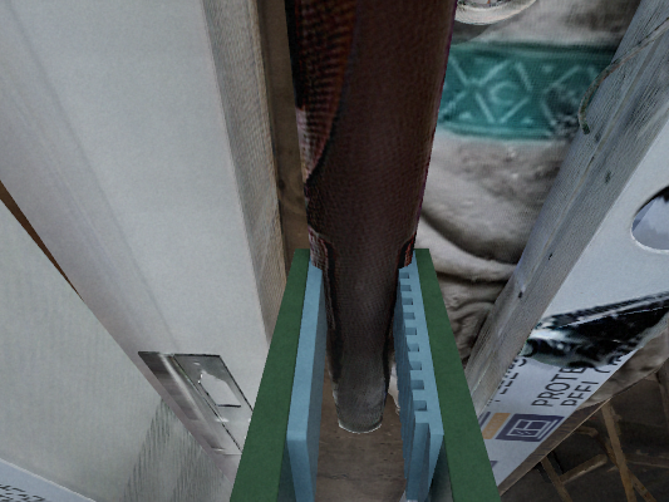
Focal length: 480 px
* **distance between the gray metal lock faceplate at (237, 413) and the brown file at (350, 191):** 24.1 cm
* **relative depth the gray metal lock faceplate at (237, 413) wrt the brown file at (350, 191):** 20.7 cm
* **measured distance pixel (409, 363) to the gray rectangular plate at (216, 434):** 27.7 cm
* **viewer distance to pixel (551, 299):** 17.4 cm
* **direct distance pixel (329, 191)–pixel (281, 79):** 10.8 cm
